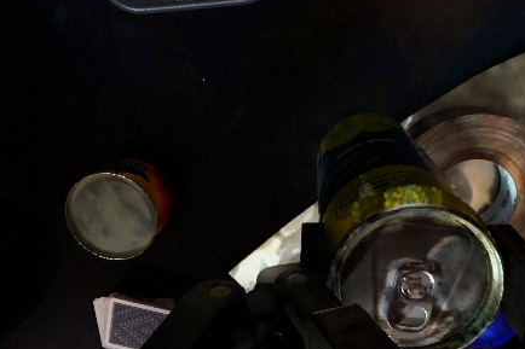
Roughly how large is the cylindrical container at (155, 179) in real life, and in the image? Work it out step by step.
Physical size: about 10.2 cm
Edge pixels: (82, 245), (159, 167)
Size in pixels = sqrt((159 - 82)^2 + (245 - 167)^2) = 110 px
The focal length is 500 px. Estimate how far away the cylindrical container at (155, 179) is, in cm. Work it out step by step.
Distance from the camera = focal length * physical size / size in pixels = 500 * 10.2 / 110 = 46.4 cm
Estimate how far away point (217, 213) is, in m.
0.51
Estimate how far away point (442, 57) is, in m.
0.45
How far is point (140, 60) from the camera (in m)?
0.47
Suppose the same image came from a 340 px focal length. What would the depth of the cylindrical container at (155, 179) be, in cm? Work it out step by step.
Distance from the camera = focal length * physical size / size in pixels = 340 * 10.2 / 110 = 31.5 cm
